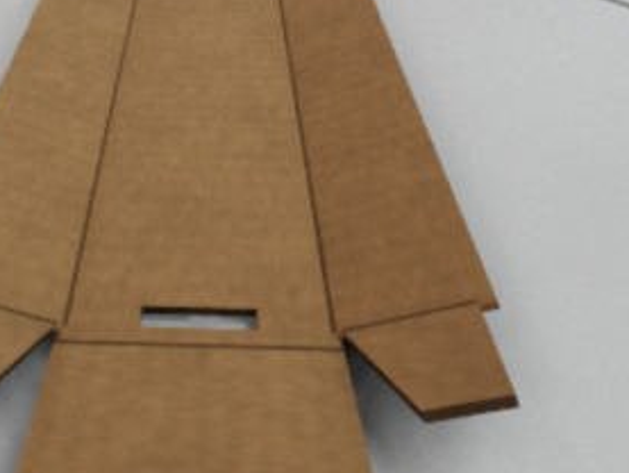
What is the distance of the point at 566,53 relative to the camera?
0.690ft

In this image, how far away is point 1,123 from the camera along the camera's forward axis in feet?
0.43

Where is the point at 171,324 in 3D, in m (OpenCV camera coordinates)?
(-0.029, 0.016, 0.121)

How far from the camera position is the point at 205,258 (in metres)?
0.13

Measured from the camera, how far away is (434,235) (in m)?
0.13

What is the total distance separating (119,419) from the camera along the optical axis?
0.331 ft

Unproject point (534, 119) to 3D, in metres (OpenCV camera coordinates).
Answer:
(0.057, -0.034, 0.183)

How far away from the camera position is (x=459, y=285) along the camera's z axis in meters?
0.12

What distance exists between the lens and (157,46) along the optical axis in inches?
7.08

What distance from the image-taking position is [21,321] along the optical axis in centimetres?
10.7

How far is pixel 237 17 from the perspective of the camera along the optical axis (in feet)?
0.65

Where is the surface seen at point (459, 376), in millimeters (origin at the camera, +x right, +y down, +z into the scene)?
(20, 20, 106)
